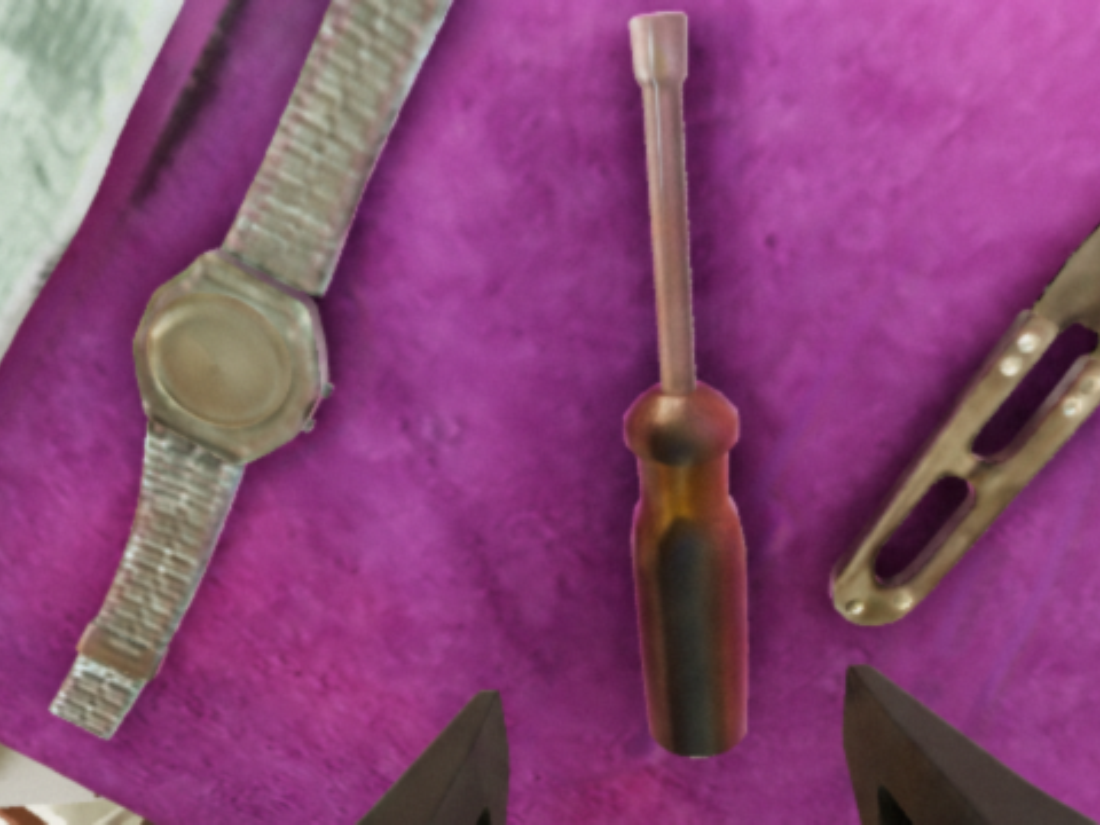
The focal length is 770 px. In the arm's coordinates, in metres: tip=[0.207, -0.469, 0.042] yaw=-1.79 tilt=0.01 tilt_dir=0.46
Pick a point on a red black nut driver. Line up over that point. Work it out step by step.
Red black nut driver: at (693, 594)
Spot straight below the gripper: (660, 586)
Gap right in the picture ≈ 0.006 m
Gap up in the picture ≈ -0.002 m
Picture right, in the arm's axes = (cos(yaw), sin(yaw)) = (cos(-1.79), sin(-1.79)) = (-0.217, -0.976)
Picture up, in the arm's axes = (-sin(yaw), cos(yaw)) = (0.976, -0.217)
Move = gap right × picture right + gap up × picture up = 0.006 × (-0.217, -0.976) + (-0.002) × (0.976, -0.217) = (-0.003, -0.005) m
Target = tip + move = (0.207, -0.469) + (-0.003, -0.005) = (0.204, -0.474) m
Length of the move = √((-0.003)² + (-0.005)²) = 0.006 m
Already lined up (within 0.02 m)? 0.006 < 0.02, so yes
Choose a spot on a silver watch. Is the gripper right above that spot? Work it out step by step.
Silver watch: at (221, 351)
Spot straight below the gripper: (660, 586)
Gap right in the picture ≈ -0.075 m
Gap up in the picture ≈ 0.044 m
Picture right, in the arm's axes = (cos(yaw), sin(yaw)) = (cos(-1.79), sin(-1.79)) = (-0.217, -0.976)
Picture up, in the arm's axes = (-sin(yaw), cos(yaw)) = (0.976, -0.217)
Move = gap right × picture right + gap up × picture up = -0.075 × (-0.217, -0.976) + 0.044 × (0.976, -0.217) = (0.059, 0.064) m
Target = tip + move = (0.207, -0.469) + (0.059, 0.064) = (0.266, -0.405) m
Length of the move = √(0.059² + 0.064²) = 0.087 m
Lined up (within 0.02 m)? 0.087 ≥ 0.02, so no
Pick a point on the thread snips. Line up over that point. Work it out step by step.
Thread snips: at (1018, 464)
Spot straight below the gripper: (660, 586)
Gap right in the picture ≈ 0.067 m
Gap up in the picture ≈ 0.013 m
Picture right, in the arm's axes = (cos(yaw), sin(yaw)) = (cos(-1.79), sin(-1.79)) = (-0.217, -0.976)
Picture up, in the arm's axes = (-sin(yaw), cos(yaw)) = (0.976, -0.217)
Move = gap right × picture right + gap up × picture up = 0.067 × (-0.217, -0.976) + 0.013 × (0.976, -0.217) = (-0.002, -0.068) m
Target = tip + move = (0.207, -0.469) + (-0.002, -0.068) = (0.205, -0.537) m
Length of the move = √((-0.002)² + (-0.068)²) = 0.068 m
Already lined up (within 0.02 m)? 0.068 ≥ 0.02, so no
